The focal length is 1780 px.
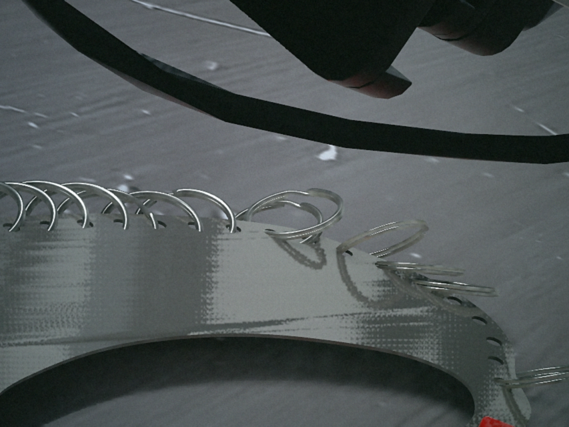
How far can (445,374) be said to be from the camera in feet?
1.310

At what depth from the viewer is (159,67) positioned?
0.174 meters

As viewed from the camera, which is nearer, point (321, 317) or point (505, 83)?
point (321, 317)

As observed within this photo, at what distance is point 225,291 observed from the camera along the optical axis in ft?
1.259

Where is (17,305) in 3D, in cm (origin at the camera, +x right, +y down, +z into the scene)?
(-5.2, 1.8, 35.0)

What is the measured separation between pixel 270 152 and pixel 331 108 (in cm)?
5.8

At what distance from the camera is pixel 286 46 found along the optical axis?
247 mm

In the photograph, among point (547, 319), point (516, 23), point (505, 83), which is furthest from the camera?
point (505, 83)

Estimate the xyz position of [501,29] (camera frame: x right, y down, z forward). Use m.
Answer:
(0.031, -0.026, 0.254)

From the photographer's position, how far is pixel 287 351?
38.8 cm

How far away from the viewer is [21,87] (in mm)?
495

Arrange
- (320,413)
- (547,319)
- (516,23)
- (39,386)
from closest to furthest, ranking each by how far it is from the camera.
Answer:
(516,23) → (39,386) → (320,413) → (547,319)

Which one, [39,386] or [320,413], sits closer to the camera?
[39,386]

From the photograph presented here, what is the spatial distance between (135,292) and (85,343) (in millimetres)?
28

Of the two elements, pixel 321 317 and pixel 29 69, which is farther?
pixel 29 69

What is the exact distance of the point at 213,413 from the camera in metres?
0.353

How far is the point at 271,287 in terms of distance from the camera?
15.44 inches

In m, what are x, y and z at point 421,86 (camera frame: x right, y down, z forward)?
(0.047, -0.043, 0.605)

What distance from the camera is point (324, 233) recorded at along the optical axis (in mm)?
457

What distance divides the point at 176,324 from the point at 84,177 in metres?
0.094

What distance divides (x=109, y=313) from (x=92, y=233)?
0.036 m

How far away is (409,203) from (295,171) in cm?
3.3

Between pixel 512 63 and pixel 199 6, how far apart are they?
125 mm
